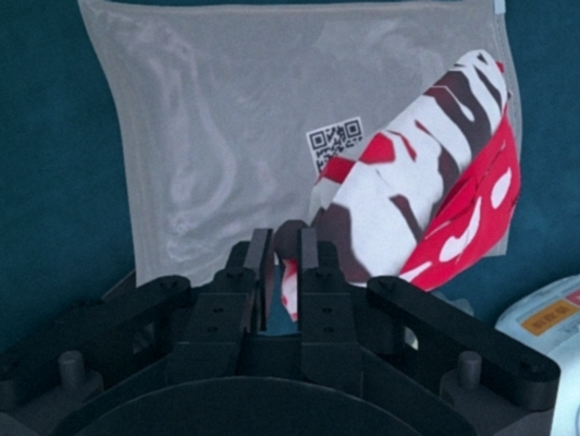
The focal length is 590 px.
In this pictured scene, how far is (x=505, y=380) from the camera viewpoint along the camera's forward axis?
0.126m

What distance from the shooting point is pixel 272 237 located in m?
0.208

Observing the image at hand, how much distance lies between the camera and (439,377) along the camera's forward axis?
0.473 ft

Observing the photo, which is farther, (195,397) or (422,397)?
(422,397)

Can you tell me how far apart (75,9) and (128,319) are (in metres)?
0.265

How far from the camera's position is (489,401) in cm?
12.7

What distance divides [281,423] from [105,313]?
3.59 inches

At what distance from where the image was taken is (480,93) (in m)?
0.334

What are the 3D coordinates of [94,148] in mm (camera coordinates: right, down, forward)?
(-124, -44, 379)

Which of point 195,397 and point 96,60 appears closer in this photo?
point 195,397

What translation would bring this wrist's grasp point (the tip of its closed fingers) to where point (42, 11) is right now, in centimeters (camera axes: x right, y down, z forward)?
(-14.1, -13.5, 13.7)

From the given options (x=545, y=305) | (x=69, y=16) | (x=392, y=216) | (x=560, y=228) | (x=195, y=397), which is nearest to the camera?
(x=195, y=397)

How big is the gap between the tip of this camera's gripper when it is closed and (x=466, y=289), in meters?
0.326

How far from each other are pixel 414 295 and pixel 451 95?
0.587ft

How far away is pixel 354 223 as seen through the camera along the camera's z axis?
23.2cm

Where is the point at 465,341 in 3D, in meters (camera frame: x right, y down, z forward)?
(0.041, 0.029, 0.136)

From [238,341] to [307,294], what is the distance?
24mm

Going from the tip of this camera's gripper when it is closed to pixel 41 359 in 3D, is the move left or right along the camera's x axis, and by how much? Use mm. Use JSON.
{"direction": "left", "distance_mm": 53}

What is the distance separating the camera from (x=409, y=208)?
0.798ft

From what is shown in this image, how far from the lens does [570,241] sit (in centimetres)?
50.9

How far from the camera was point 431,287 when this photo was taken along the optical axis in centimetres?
33.7

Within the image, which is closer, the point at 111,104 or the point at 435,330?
the point at 435,330

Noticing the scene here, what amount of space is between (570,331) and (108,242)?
1.103 feet

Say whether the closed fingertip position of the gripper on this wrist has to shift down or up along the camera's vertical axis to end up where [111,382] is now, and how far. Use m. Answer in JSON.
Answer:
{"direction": "down", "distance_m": 0.025}

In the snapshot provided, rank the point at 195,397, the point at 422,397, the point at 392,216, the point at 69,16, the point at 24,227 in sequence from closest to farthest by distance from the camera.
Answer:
the point at 195,397
the point at 422,397
the point at 392,216
the point at 69,16
the point at 24,227

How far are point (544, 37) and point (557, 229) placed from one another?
6.43 inches

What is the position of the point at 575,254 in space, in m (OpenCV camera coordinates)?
(0.253, 0.032, 0.515)
